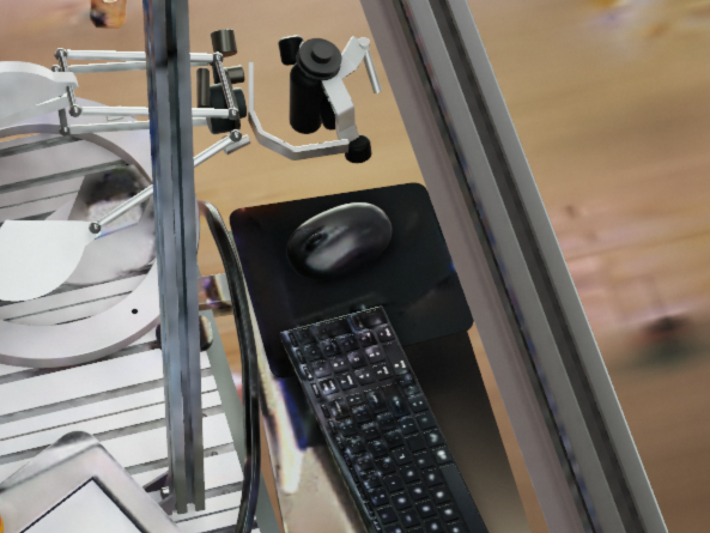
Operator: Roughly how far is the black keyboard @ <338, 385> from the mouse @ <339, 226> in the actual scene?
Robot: 0.16m.
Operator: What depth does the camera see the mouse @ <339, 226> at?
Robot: 2.82m.
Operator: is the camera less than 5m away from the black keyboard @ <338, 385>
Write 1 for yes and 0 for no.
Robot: 1
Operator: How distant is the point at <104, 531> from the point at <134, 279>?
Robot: 0.29m.
